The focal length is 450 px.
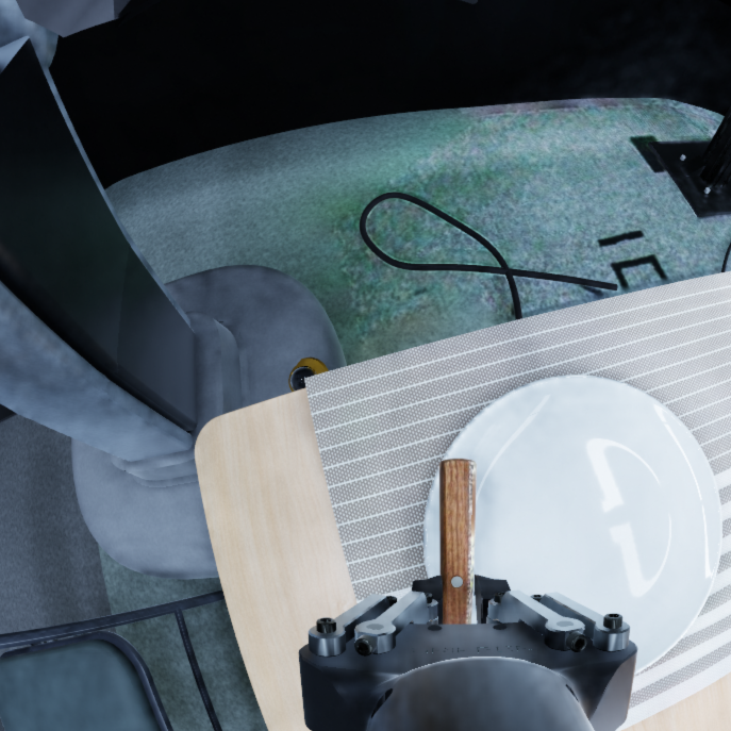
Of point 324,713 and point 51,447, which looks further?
point 51,447

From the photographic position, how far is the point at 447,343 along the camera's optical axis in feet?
1.010

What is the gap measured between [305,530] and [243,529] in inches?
1.78

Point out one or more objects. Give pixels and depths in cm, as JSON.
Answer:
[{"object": "brown wooden handled knife", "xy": [464, 480], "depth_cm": 21.5}]

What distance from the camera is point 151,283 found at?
504mm

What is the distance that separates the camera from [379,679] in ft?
0.283

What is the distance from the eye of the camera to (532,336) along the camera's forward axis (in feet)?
0.986

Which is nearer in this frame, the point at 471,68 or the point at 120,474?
the point at 120,474

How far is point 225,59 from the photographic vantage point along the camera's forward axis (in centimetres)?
81.2

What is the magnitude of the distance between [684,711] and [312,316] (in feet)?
2.325

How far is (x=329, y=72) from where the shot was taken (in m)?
0.881

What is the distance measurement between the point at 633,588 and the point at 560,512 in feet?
0.242

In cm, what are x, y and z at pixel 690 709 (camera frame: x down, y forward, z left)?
(23.6, 18.7, -22.0)

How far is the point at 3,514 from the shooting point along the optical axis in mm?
998

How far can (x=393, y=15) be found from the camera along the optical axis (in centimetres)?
74.0

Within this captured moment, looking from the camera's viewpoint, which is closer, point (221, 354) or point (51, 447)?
point (221, 354)

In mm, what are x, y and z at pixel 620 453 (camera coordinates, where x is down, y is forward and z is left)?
(55, 258, -166)

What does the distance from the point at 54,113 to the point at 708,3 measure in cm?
130.7
